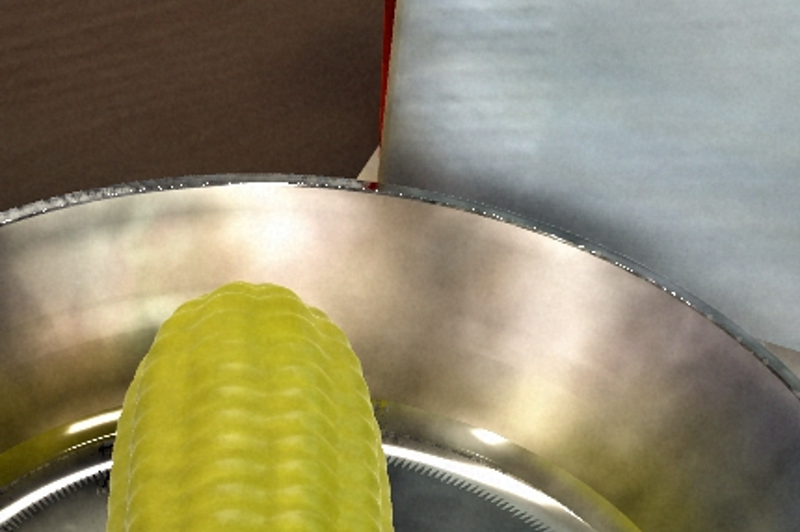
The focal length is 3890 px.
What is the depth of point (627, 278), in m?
0.482
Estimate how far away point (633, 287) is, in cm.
48.1
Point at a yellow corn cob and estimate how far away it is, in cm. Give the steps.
Location: (252, 387)
Edge pixels: (110, 476), (386, 476)
Apparent size = 386 - 110 = 276 px
True size ≈ 3.2 cm
Depth = focal length × true size / apparent size = 3890 × 3.2 / 276 = 45.1 cm
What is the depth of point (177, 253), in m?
0.484
